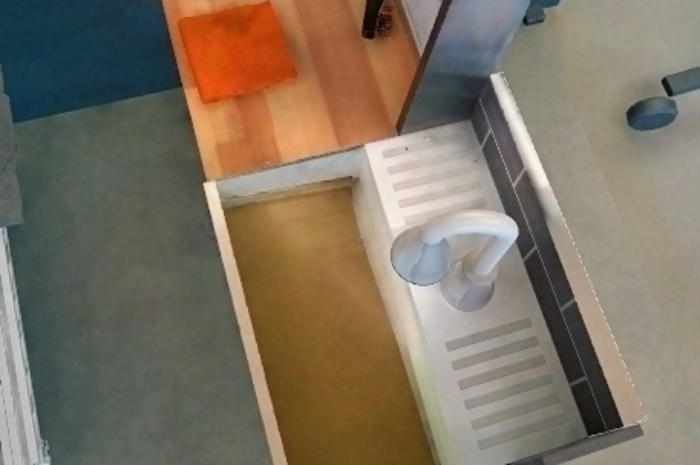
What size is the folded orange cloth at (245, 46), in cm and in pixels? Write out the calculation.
True size ≈ 10.6 cm
Edges: (190, 63), (284, 35)
Size in pixels = √((284 - 190)² + (63 - 35)²) = 98 px
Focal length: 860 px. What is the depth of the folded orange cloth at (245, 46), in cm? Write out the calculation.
Distance from the camera = focal length × true size / size in pixels = 860 × 10.6 / 98 = 93.0 cm
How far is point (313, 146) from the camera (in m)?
0.898
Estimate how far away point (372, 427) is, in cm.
87.8
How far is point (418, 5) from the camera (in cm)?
91.3
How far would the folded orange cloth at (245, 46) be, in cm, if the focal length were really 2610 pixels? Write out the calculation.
Distance from the camera = focal length × true size / size in pixels = 2610 × 10.6 / 98 = 282.3 cm
